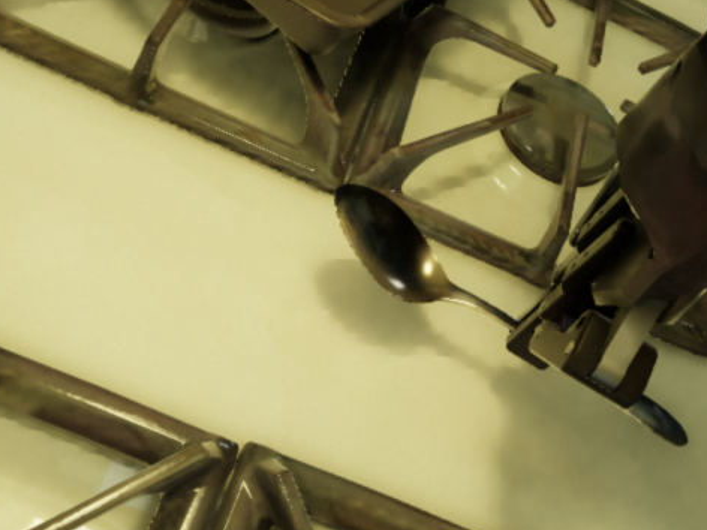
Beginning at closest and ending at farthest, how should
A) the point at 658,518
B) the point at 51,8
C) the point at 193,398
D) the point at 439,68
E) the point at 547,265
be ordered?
1. the point at 193,398
2. the point at 658,518
3. the point at 547,265
4. the point at 51,8
5. the point at 439,68

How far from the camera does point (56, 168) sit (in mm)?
398

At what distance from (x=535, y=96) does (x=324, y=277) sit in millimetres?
204

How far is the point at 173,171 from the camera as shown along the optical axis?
0.417 meters

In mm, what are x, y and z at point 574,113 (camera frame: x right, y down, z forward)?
(139, -95, 533)

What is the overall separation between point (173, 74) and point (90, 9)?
0.059m

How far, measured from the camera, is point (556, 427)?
414 mm

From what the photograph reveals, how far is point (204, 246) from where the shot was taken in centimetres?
40.3

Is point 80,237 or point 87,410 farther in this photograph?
point 80,237

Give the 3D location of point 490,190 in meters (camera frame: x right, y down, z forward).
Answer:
(0.082, -0.044, 0.512)

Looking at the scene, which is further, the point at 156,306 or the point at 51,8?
the point at 51,8

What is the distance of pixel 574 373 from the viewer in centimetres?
27.7

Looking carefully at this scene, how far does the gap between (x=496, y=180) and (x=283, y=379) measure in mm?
204

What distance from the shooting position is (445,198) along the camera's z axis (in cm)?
49.8

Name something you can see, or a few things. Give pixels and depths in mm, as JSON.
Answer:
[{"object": "burner grate", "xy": [138, 89], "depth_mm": 420}, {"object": "silver spoon", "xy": [394, 255], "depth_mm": 382}]

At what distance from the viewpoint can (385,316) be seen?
1.361ft

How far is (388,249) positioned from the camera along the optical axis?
38.0cm

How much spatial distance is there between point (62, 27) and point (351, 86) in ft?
0.522
